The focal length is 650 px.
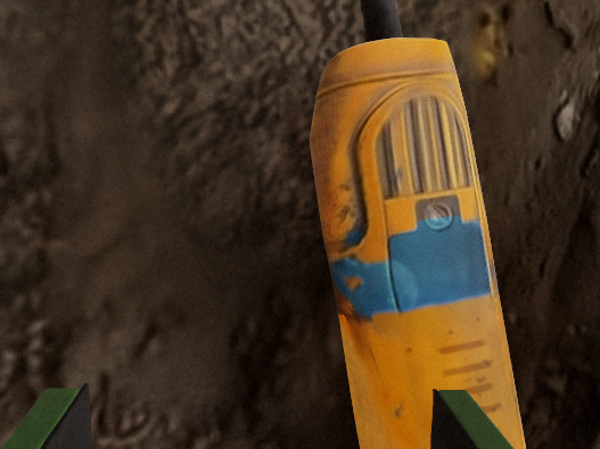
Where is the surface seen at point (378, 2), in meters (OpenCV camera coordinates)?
(0.030, -0.086, 0.262)

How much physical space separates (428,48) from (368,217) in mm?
70

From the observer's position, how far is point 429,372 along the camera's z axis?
0.761 ft

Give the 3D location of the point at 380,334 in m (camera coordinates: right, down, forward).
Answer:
(0.029, 0.040, 0.237)

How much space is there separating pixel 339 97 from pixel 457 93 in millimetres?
45

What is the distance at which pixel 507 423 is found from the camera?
0.783 ft

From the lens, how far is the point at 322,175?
0.254m

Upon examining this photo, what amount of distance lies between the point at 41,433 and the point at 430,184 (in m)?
0.170

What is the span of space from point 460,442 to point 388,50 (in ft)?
0.557

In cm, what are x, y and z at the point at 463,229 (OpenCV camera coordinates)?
(5.9, 0.2, 24.2)

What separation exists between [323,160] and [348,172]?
0.046 feet

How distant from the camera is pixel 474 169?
0.252m

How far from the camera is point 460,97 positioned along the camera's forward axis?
256mm

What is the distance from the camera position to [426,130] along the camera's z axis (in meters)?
0.243

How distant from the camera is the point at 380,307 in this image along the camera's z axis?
0.237 meters

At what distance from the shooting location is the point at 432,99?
9.69 inches

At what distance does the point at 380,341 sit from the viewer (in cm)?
23.7
